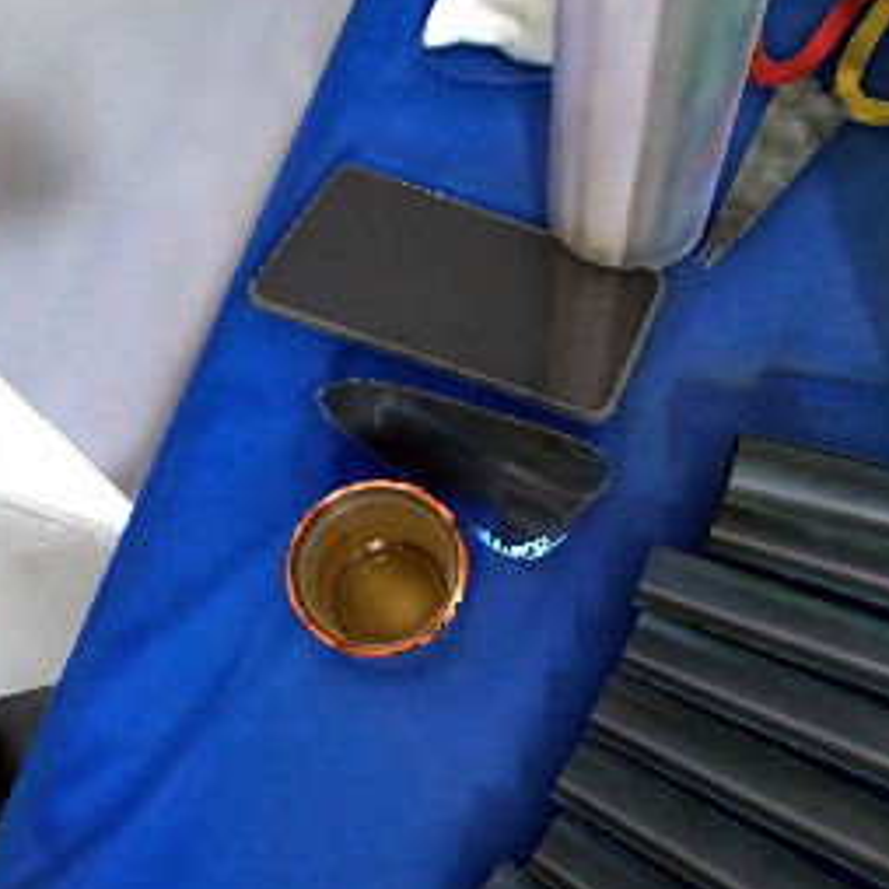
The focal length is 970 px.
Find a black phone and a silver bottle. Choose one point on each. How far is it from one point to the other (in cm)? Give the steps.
Black phone: at (484, 334), depth ≈ 40.4 cm
Silver bottle: at (652, 92), depth ≈ 31.3 cm
Difference in the image plane ≈ 7.5 cm
Depth difference = 40.4 - 31.3 = 9.1 cm
Straight-line distance = √(difference in the image plane² + depth difference²) = √(7.5² + 9.1²) = 11.8 cm
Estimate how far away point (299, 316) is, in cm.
42.3
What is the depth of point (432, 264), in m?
0.42
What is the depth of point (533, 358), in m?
0.40
